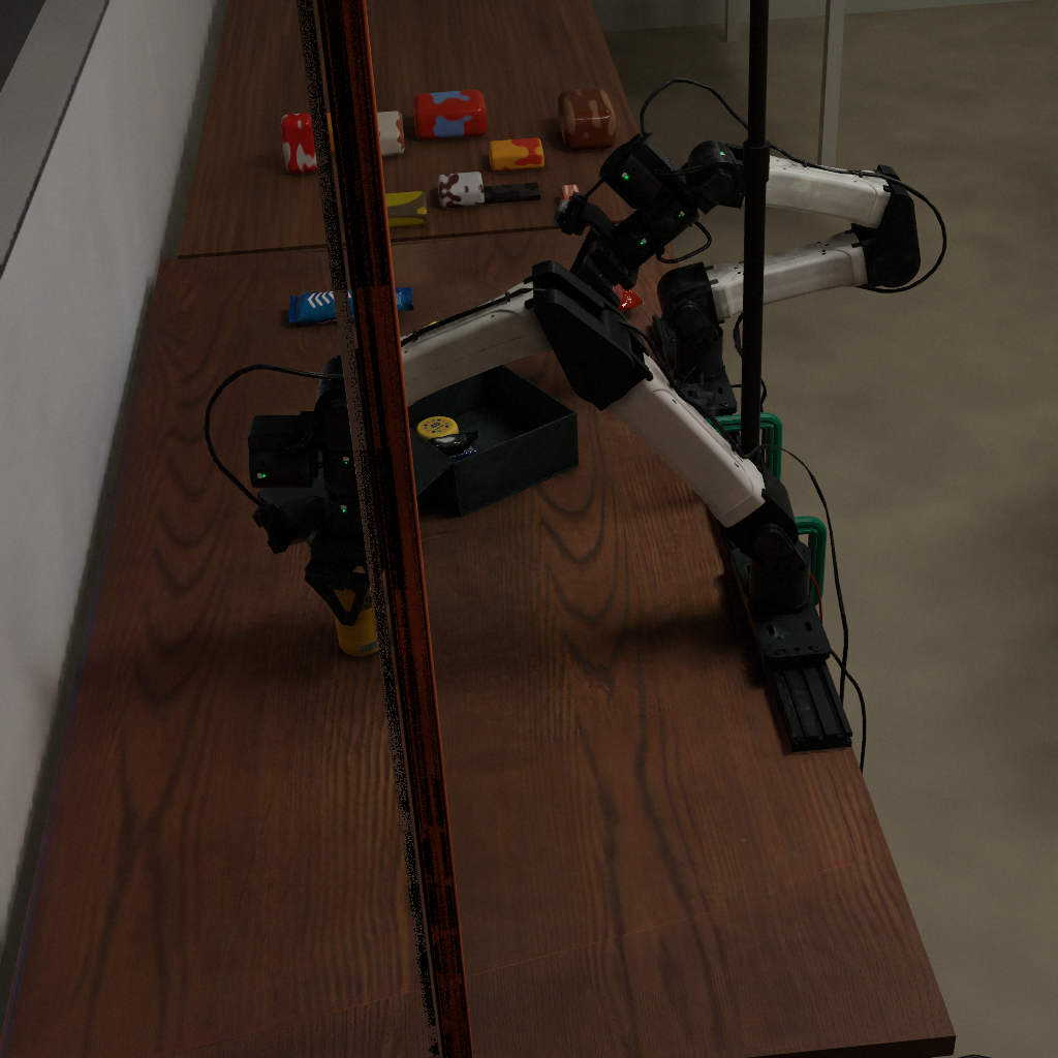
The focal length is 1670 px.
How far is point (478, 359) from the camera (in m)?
1.598
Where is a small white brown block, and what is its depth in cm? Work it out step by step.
Location: (458, 195)
Endpoints: (439, 191), (483, 188)
Size in pixels = sqrt((483 - 439)^2 + (191 - 188)^2) = 44 px
Physical size ≈ 7.3 cm
Depth = focal length * physical size / size in pixels = 1670 * 7.3 / 44 = 277.1 cm
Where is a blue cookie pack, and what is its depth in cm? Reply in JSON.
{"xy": [316, 305], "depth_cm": 242.3}
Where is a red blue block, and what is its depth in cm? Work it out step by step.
Location: (456, 115)
Endpoints: (414, 117), (485, 112)
Size in pixels = sqrt((485 - 414)^2 + (117 - 112)^2) = 71 px
Physical size ≈ 12.6 cm
Depth = focal length * physical size / size in pixels = 1670 * 12.6 / 71 = 296.4 cm
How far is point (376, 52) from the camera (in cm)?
339.6
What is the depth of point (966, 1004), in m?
2.295
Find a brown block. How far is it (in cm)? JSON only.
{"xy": [584, 110], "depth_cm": 289.1}
